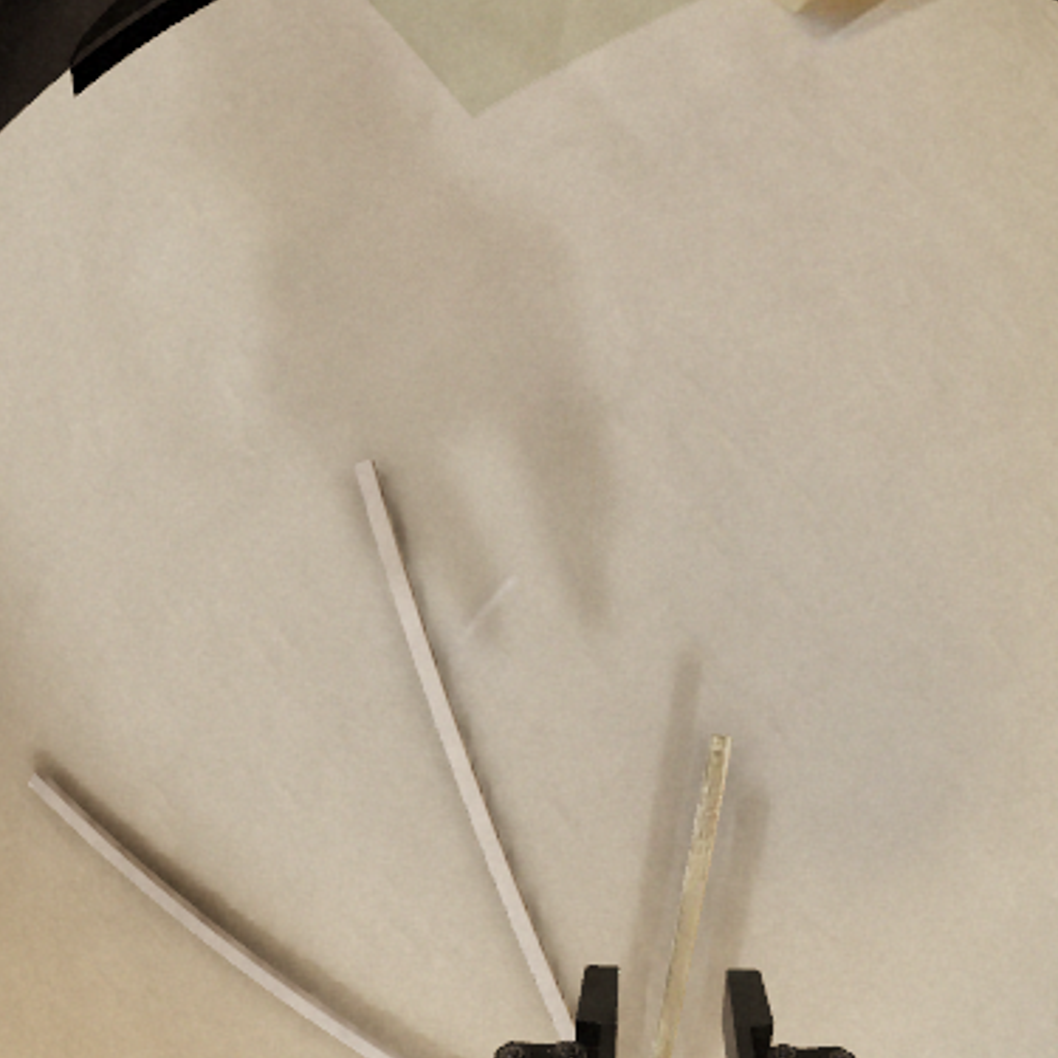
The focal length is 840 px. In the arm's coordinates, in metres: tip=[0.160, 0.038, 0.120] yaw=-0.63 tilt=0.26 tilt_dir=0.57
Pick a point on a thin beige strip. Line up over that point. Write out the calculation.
Thin beige strip: pixel (723, 754)
Going straight down, the gripper lands at: (641, 908)
Offset right in the picture: about 0.016 m
Offset up in the picture: about 0.049 m
Picture right, in the arm's axes = (cos(yaw), sin(yaw)) = (cos(-0.63), sin(-0.63)) = (0.808, -0.589)
Picture up, in the arm's axes = (-sin(yaw), cos(yaw)) = (0.589, 0.808)
Move = offset right * picture right + offset up * picture up = 0.016 * (0.808, -0.589) + 0.049 * (0.589, 0.808) = (0.042, 0.030) m
Target = tip + move = (0.160, 0.038) + (0.042, 0.030) = (0.202, 0.068) m
Length of the move = sqrt(0.042^2 + 0.030^2) = 0.052 m
Lined up already (within 0.02 m)? 0.052 >= 0.02, so no
